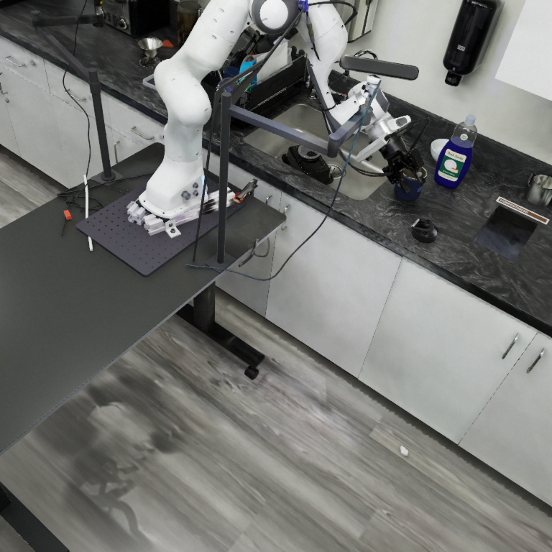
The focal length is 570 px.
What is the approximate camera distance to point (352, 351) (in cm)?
224.5

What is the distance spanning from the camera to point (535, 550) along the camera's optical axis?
2039mm

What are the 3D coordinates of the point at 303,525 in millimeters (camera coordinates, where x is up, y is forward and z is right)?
(-884, 2020, 98)

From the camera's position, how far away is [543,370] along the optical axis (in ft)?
5.63

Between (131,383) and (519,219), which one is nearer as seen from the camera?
(519,219)

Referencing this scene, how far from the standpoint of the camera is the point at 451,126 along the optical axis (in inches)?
82.87

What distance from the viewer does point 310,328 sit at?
7.663 ft

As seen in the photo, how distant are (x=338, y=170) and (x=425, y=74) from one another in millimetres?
477

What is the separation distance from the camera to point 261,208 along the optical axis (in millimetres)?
1874

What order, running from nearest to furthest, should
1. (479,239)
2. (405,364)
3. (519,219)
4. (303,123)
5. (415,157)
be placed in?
(415,157) → (519,219) → (405,364) → (479,239) → (303,123)

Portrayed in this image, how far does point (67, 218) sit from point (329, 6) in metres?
0.97

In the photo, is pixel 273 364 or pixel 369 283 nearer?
pixel 369 283

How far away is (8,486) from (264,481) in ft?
2.99

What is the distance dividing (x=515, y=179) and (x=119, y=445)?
1772 millimetres

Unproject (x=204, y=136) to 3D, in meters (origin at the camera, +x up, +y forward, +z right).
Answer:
(0.509, 2.072, -0.261)

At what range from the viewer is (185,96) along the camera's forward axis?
4.831 feet

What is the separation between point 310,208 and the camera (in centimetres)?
194.1
